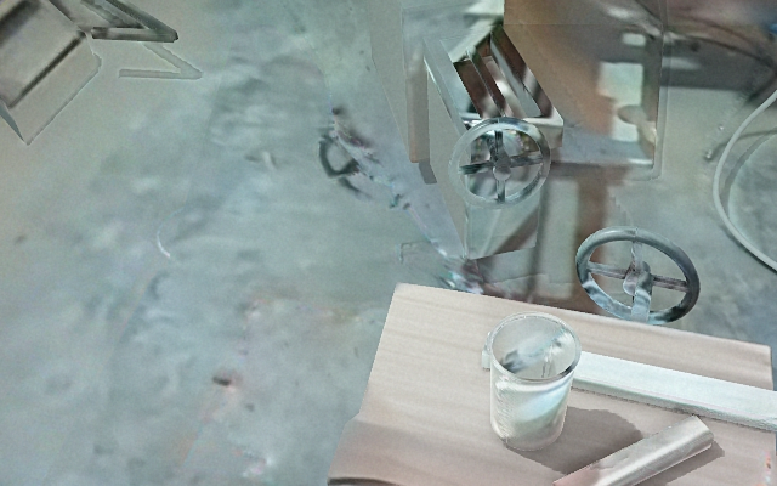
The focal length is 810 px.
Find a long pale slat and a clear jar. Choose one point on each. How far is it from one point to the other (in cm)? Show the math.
Long pale slat: pixel (647, 389), depth ≈ 107.7 cm
Clear jar: pixel (546, 369), depth ≈ 106.6 cm
Difference in the image plane ≈ 13.8 cm
Depth difference = 107.7 − 106.6 = 1.1 cm
Straight-line distance = √(difference in the image plane² + depth difference²) = √(13.8² + 1.1²) = 13.8 cm
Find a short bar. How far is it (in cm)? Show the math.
Position in the image: (670, 444)
Edge pixels: (626, 447), (642, 480)
Size in pixels = √((642 − 626)² + (480 − 447)²) = 37 px
Actual size ≈ 4.4 cm
Distance from the camera = focal length × actual size / size in pixels = 810 × 4.4 / 37 = 96.3 cm
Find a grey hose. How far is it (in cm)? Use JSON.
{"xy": [755, 253], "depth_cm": 192.7}
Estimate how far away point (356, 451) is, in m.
1.073
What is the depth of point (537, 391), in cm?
95.0
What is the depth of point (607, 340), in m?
1.182
